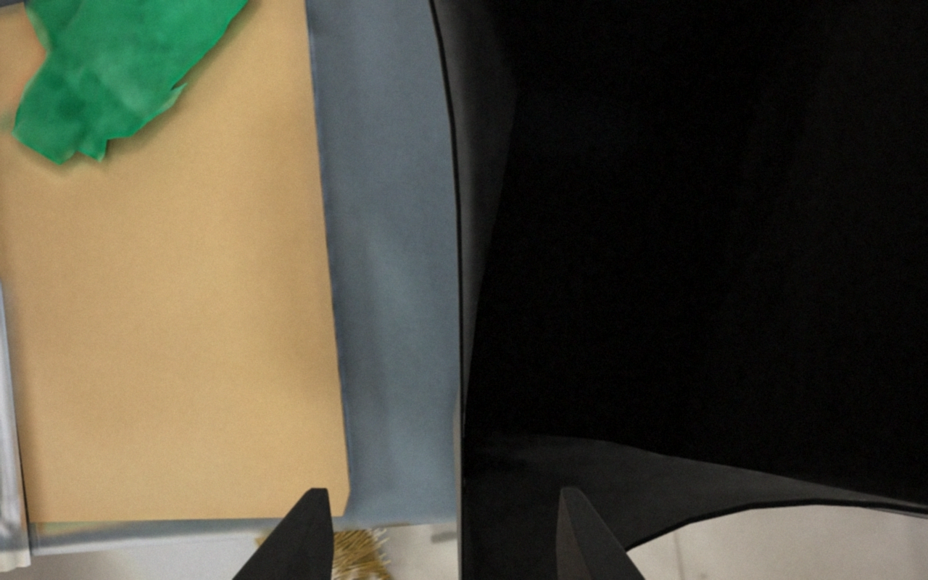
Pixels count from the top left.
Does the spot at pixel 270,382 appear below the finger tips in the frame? no
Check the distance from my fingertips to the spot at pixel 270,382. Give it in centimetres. around 39.5 centimeters
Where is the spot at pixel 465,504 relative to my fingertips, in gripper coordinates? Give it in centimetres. right: 0.4 centimeters; down: 11.1 centimeters; forward: 10.6 centimeters
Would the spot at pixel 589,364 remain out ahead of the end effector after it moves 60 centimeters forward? no
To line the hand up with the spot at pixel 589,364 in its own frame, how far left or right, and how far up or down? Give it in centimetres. right: 8.2 centimeters; down: 19.2 centimeters
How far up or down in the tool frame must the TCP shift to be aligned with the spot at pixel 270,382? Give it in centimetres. down: 21.5 centimeters
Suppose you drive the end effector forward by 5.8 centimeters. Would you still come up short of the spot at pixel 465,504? yes
